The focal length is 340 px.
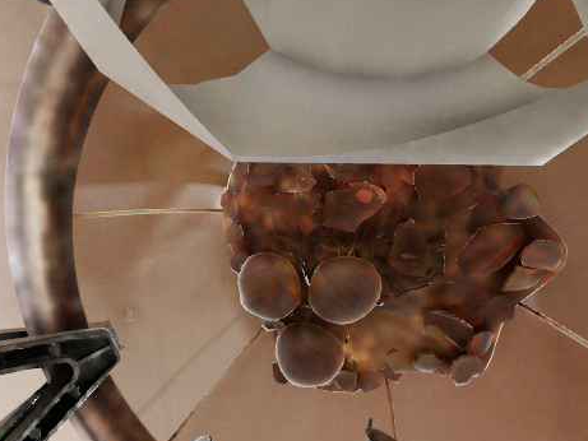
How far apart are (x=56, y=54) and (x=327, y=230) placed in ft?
0.335

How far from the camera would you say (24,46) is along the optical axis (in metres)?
0.188

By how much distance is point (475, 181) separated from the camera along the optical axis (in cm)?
12.4

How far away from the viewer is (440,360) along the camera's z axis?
0.456 feet

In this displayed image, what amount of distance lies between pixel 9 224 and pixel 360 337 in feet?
0.432

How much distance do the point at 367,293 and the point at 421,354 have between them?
3.8cm

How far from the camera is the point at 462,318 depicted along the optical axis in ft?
0.435

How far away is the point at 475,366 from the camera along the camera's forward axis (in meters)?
0.129

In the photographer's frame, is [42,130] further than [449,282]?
No

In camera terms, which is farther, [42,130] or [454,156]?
[42,130]

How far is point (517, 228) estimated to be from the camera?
123mm

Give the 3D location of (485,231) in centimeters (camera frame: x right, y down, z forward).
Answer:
(6.8, 0.5, 12.5)

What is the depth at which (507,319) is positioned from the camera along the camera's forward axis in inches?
5.02

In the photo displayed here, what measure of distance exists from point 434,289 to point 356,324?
3.4 cm

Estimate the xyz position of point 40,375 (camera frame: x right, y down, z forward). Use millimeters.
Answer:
(-193, 119, 241)

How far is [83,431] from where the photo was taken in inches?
4.19

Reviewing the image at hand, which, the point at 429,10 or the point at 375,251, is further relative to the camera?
the point at 375,251

